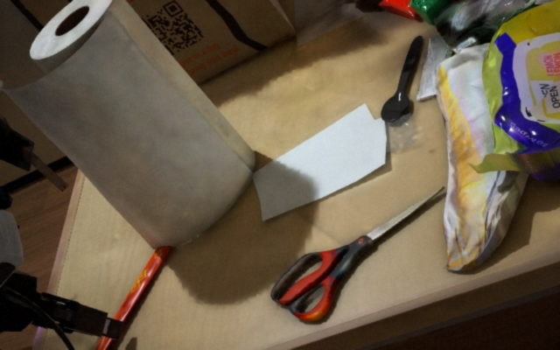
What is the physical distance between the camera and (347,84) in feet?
3.475

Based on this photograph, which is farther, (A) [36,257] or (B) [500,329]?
(A) [36,257]

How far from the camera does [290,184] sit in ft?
3.243

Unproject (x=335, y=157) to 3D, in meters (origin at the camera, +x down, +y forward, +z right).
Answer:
(-0.021, 0.977, 0.064)

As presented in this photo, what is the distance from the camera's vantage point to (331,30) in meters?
1.157

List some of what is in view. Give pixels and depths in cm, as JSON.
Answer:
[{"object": "scissors", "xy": [332, 269], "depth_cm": 86.0}, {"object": "utensil", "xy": [393, 109], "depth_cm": 97.6}, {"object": "paper towel roll", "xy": [101, 120], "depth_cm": 89.2}, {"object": "white napkin", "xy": [286, 174], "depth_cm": 100.4}, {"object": "small clear wrapper", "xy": [396, 129], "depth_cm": 94.9}]

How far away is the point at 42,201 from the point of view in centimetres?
286.8

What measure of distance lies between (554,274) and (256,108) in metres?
0.508

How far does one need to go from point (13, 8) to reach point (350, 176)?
1.805m

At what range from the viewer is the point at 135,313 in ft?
3.242

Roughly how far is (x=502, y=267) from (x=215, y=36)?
0.586 metres

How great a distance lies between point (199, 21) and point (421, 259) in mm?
521

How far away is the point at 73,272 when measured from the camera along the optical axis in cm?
110.9

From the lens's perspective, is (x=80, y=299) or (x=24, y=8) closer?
(x=80, y=299)

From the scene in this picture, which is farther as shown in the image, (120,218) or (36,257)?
(36,257)

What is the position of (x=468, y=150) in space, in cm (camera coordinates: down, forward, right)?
(-2.4, 84.4, 18.9)

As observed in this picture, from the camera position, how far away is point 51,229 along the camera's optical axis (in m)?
2.721

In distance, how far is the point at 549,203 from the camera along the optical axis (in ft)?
2.548
